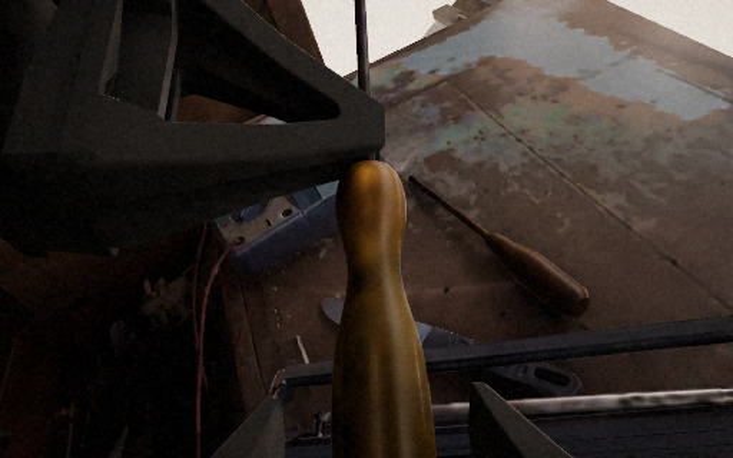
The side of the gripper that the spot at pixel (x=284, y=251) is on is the left.
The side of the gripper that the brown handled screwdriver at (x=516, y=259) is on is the right.
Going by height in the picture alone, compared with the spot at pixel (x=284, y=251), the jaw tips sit lower.
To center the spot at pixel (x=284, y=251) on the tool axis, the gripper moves 6.4 centimeters to the left and 8.8 centimeters down.
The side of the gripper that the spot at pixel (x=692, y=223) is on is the right.
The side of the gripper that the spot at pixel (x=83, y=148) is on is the left.
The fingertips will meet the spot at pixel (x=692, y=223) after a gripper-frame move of 21.1 centimeters to the right, 4.1 centimeters down and 20.3 centimeters forward.
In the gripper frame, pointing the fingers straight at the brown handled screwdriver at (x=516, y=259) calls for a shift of 9.5 centimeters to the right and 5.9 centimeters down.
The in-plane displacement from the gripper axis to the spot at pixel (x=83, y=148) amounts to 5.7 centimeters to the left and 5.9 centimeters up.
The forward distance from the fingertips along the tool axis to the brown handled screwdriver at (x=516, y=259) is 19.0 centimeters.
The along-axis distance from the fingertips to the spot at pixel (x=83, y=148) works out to 0.9 centimeters.
